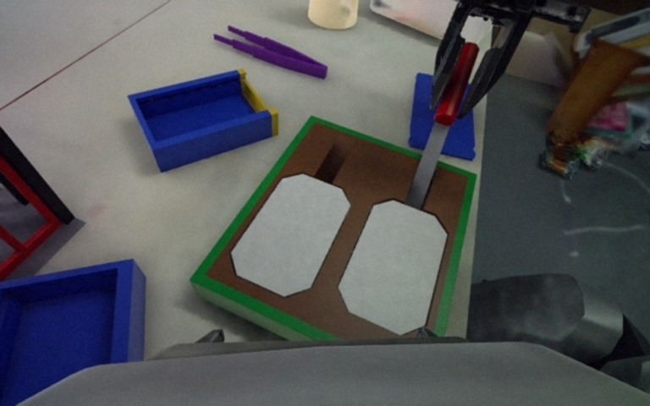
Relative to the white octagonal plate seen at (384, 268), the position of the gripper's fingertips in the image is lower.
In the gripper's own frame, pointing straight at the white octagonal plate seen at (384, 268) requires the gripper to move down.
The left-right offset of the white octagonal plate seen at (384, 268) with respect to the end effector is 3.8 cm right.
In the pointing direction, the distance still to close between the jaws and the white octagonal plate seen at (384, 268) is 7.1 cm.
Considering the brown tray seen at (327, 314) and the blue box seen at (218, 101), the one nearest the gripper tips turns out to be the brown tray.
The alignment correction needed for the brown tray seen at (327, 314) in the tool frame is 0.3 cm right and 3.1 cm down.
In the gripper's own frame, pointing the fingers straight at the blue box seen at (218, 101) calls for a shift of 9.5 cm left and 5.1 cm up.
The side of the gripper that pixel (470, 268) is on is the right.
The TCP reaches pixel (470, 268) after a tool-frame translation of 10.3 cm right, 4.0 cm down and 9.7 cm forward.
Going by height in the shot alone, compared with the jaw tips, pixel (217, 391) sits lower.
